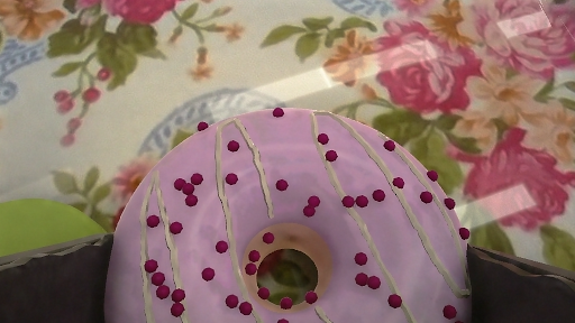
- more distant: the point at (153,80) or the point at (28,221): the point at (153,80)
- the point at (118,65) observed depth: 13.7 cm
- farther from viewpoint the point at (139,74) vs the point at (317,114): the point at (139,74)
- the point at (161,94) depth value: 13.4 cm
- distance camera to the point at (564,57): 14.2 cm
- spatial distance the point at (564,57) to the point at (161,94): 11.5 cm
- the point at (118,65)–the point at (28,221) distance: 4.9 cm
